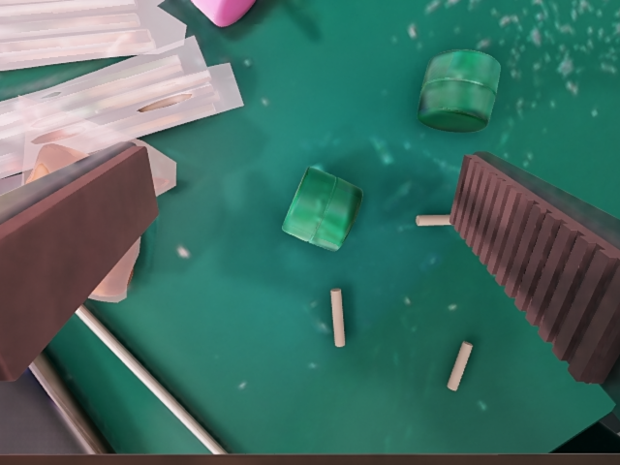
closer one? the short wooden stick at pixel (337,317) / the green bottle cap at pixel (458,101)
Of the green bottle cap at pixel (458,101) and the short wooden stick at pixel (337,317), the one nearer the lens is the green bottle cap.
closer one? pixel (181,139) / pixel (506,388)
Of pixel (506,388) and pixel (181,139), the one nearer the lens is pixel (181,139).
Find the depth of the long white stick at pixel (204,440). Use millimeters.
Measured from the camera, the long white stick at pixel (204,440) is 188 millimetres away.
